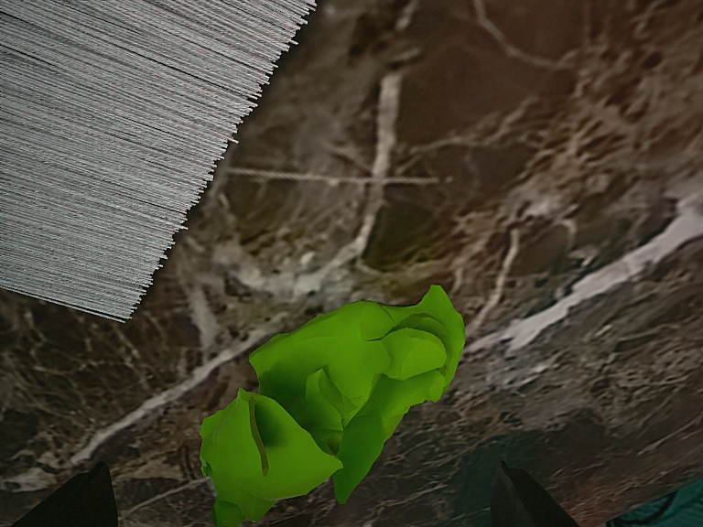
fingertip-to-spot at 569,487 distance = 14 cm
the spot at 456,276 side relative to gripper (left/right) = right
wrist image vertical delta from the tool axis to the spot at 456,276 = 4 cm up
fingertips to the spot at 564,478 along approach axis = 7 cm
the spot at 564,478 left-right offset from the fingertips = 9 cm to the right
